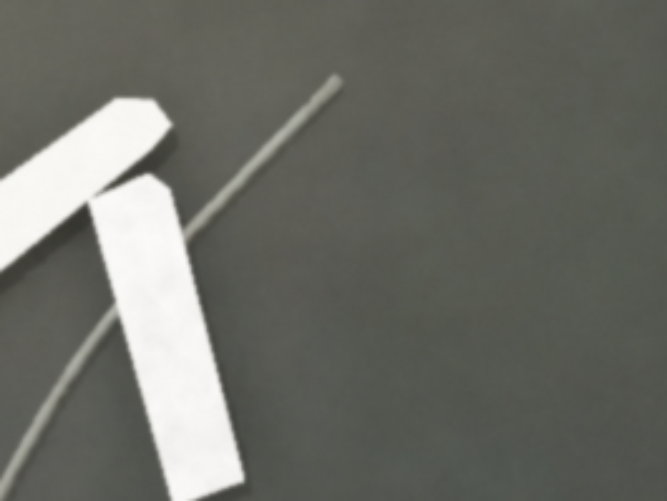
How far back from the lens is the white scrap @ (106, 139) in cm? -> 21.3cm
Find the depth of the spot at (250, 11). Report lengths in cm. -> 21.8cm
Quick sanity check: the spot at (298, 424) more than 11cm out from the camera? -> yes
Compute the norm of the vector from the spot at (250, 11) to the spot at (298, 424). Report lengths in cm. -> 4.0cm
